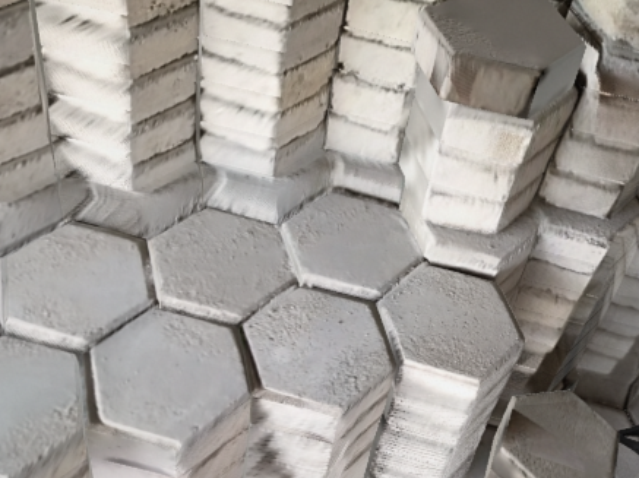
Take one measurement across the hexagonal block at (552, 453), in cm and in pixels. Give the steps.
True size ≈ 20.7 cm
Edge pixels: (495, 446), (617, 461)
Size in pixels = sqrt((617 - 495)^2 + (461 - 446)^2) = 123 px
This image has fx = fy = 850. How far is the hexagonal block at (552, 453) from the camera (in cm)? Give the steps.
Depth = focal length * true size / size in pixels = 850 * 20.7 / 123 = 143.0 cm
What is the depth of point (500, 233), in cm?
128.6
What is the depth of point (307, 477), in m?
1.19
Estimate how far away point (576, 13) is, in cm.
116.5
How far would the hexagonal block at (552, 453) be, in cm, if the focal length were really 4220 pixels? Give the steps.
Depth = focal length * true size / size in pixels = 4220 * 20.7 / 123 = 710.2 cm
